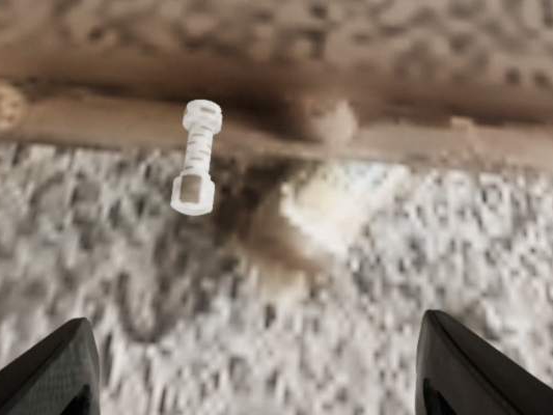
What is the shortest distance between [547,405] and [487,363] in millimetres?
12

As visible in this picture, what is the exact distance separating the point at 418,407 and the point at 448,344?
19 mm

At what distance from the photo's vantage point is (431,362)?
0.294 ft

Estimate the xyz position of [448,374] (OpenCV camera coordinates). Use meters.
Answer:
(0.027, 0.026, 0.082)

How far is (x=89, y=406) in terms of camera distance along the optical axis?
0.298 feet

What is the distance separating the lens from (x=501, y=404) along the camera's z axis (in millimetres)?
66

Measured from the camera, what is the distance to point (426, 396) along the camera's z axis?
0.302 ft

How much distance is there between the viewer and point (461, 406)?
78 millimetres

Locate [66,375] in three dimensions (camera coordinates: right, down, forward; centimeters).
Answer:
(-3.4, 2.7, 8.3)

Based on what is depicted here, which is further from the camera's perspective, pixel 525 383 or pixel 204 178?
pixel 204 178

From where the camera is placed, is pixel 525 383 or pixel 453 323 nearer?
pixel 525 383

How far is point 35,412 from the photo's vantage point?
0.072 metres

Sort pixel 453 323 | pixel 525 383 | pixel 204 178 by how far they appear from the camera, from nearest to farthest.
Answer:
pixel 525 383 → pixel 453 323 → pixel 204 178

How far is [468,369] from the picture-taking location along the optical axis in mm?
75

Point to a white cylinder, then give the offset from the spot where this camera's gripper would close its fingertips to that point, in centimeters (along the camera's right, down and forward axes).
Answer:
[190, 201], offset (-3.4, -2.8, 13.0)

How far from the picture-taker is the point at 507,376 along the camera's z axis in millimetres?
73

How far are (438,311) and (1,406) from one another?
72 millimetres
